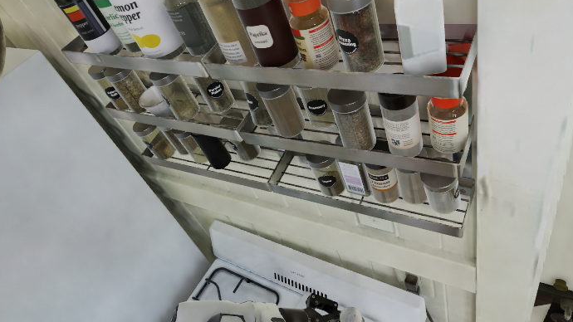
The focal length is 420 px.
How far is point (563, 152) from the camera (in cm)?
50.0
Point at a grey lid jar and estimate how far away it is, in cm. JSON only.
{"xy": [363, 51], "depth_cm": 42.1}
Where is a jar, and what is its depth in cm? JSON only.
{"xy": [362, 129], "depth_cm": 50.9}
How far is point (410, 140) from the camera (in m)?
0.492
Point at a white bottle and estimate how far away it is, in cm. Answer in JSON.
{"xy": [410, 10], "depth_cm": 37.0}
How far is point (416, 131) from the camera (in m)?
0.488
